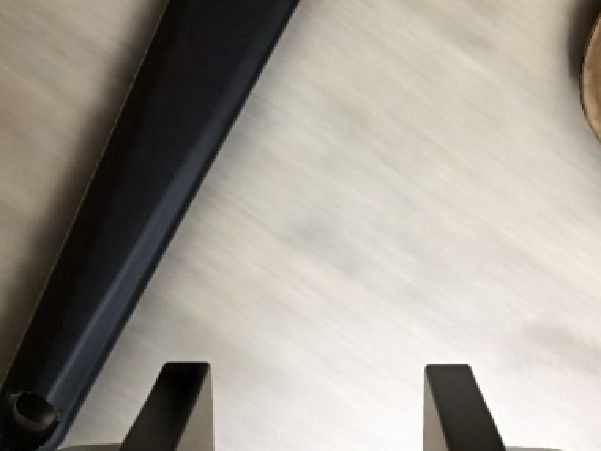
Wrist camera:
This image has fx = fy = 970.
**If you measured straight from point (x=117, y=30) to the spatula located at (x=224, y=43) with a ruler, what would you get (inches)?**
1.2 inches

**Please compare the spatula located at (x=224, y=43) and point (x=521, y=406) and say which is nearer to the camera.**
The spatula located at (x=224, y=43)

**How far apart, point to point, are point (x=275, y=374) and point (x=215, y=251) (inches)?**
1.5 inches

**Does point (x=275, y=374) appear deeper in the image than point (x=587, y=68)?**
Yes

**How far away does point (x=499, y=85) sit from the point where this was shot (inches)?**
9.6 inches

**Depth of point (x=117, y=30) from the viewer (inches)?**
9.5 inches

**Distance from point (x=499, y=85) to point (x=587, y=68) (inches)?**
0.9 inches

